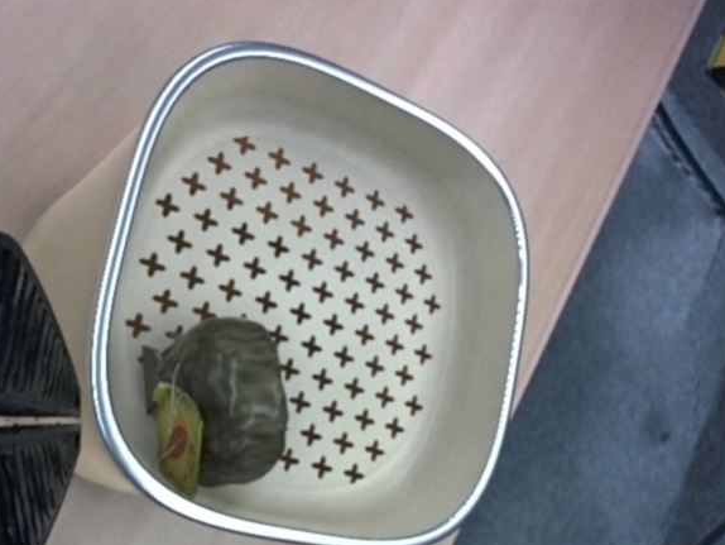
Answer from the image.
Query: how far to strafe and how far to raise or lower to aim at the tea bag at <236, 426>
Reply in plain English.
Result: Needs 2.0cm right and 0.2cm down to point at the tea bag at <236, 426>.
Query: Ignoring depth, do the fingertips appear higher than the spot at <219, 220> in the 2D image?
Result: No.
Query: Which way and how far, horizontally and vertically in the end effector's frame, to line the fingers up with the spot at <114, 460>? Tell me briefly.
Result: Move 1.0cm left and 1.0cm down.
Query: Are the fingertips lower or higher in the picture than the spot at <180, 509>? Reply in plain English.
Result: In the picture, the fingertips appear higher than the spot at <180, 509>.
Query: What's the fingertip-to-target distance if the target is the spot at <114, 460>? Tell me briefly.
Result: That's about 5.2cm.
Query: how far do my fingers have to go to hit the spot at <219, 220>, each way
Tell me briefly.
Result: The move is 0.2cm right, 6.1cm up and 9.8cm forward.
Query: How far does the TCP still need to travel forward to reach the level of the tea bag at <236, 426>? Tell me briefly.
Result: Something like 5.7cm.
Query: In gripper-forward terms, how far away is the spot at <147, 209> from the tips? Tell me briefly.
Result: About 8.3cm.
